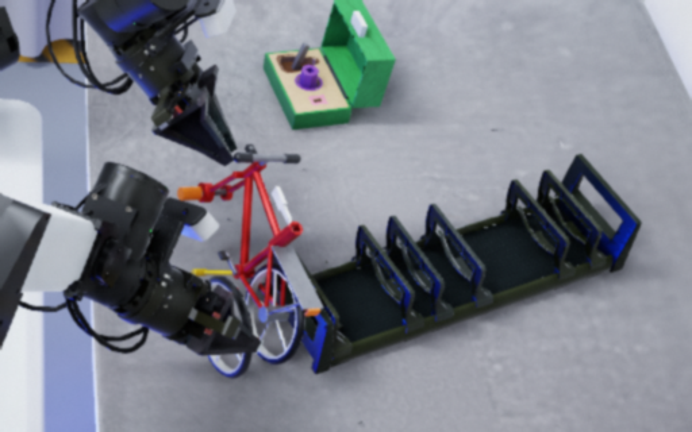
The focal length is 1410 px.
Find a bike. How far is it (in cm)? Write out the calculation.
Location: (299, 294)
Edge pixels: (237, 152), (268, 363)
Apparent span = sqrt((268 - 237)**2 + (363 - 152)**2) = 213 px
Real span ~ 21.0 cm
Distance = focal length * real span / apparent span = 1410 * 21.0 / 213 = 139.0 cm
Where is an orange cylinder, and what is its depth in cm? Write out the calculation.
Location: (198, 193)
Edge pixels: (177, 193), (204, 193)
Apparent span = 204 - 177 = 27 px
Real span ~ 2.7 cm
Distance = focal length * real span / apparent span = 1410 * 2.7 / 27 = 141.0 cm
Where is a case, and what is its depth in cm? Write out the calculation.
Location: (348, 45)
Edge pixels: (277, 98), (383, 38)
Apparent span = sqrt((383 - 277)**2 + (98 - 38)**2) = 122 px
Real span ~ 14.7 cm
Distance = focal length * real span / apparent span = 1410 * 14.7 / 122 = 169.9 cm
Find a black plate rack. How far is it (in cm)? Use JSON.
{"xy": [579, 238], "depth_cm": 156.7}
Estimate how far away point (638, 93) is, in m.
1.817
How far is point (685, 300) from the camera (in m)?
1.562
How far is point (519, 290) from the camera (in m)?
1.506
